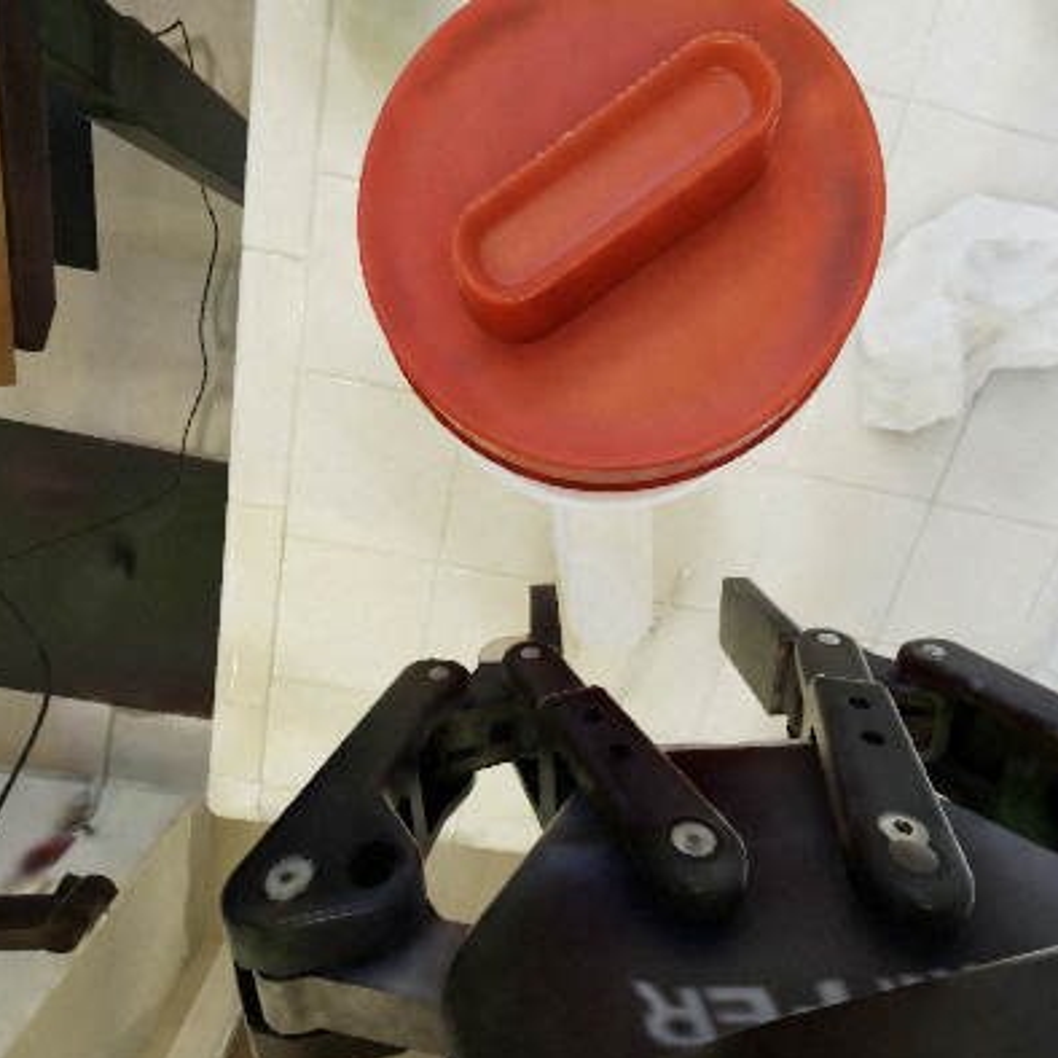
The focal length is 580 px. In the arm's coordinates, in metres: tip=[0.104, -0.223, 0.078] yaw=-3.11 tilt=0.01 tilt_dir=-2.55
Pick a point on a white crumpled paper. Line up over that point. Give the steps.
White crumpled paper: at (1011, 312)
Spot straight below the gripper: (618, 575)
Gap right in the picture ~ 0.254 m
Gap up in the picture ~ 0.090 m
Picture right, in the arm's axes = (cos(yaw), sin(yaw)) = (cos(-3.11), sin(-3.11)) = (-1.000, -0.032)
Picture up, in the arm's axes = (-sin(yaw), cos(yaw)) = (0.032, -1.000)
Move = gap right * picture right + gap up * picture up = 0.254 * (-1.000, -0.032) + 0.090 * (0.032, -1.000) = (-0.251, -0.098) m
Goal = tip + move = (0.104, -0.223) + (-0.251, -0.098) = (-0.147, -0.321) m
Length of the move = sqrt((-0.251)**2 + (-0.098)**2) = 0.269 m
Lined up already (within 0.02 m)? 0.269 >= 0.02, so no
